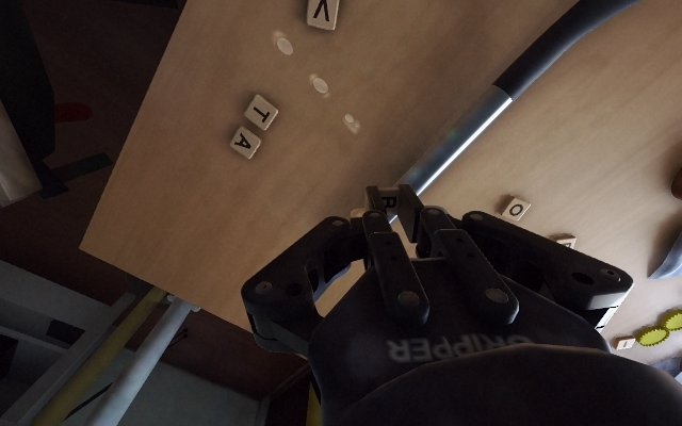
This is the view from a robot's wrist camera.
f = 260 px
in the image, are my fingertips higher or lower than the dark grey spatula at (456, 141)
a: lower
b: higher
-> a
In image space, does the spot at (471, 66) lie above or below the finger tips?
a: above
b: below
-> a
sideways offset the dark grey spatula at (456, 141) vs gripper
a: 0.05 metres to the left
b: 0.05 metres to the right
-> b
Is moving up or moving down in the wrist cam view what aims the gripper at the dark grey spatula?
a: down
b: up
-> b
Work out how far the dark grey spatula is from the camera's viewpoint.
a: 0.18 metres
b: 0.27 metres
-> a
